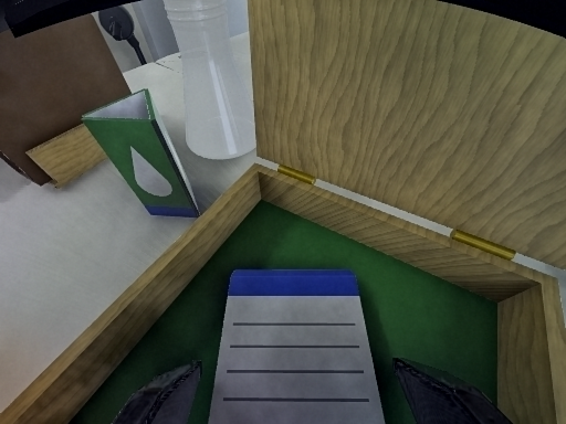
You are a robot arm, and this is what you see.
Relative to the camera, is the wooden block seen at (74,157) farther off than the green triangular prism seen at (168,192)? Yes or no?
yes

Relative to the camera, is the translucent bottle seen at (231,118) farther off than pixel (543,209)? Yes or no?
yes

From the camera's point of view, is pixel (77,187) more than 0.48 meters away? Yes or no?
no

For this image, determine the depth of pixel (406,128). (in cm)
8.6 centimeters

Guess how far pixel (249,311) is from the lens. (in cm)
9.8 centimeters

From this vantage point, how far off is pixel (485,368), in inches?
3.6 inches

